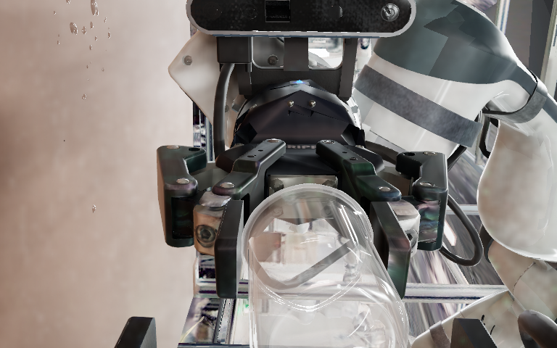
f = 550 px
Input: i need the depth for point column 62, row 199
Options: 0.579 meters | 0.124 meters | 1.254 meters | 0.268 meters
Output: 0.579 meters
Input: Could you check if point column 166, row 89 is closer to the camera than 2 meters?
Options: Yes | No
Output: Yes
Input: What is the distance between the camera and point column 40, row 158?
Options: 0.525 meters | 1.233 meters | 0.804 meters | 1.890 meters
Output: 0.525 meters
